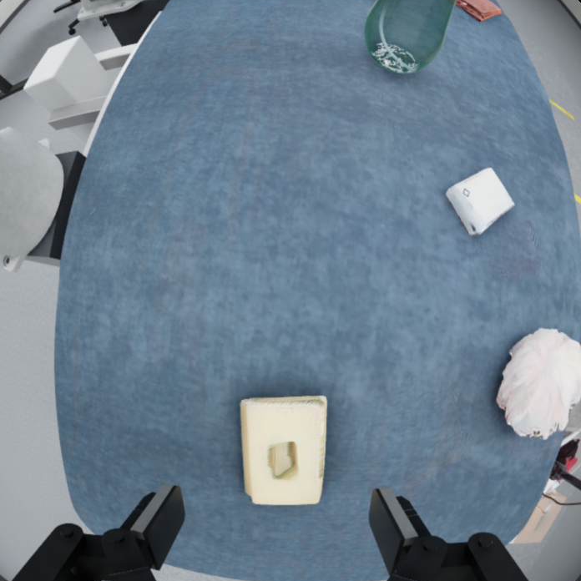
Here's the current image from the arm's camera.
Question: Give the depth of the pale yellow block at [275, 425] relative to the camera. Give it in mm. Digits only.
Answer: 222

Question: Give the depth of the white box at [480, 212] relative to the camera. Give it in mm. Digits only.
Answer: 249

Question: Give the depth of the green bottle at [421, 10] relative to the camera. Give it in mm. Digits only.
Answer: 167

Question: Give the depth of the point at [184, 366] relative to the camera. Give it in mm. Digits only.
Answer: 251

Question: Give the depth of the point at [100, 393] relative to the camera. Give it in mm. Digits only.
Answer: 246

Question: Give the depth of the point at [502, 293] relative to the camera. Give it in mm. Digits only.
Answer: 265

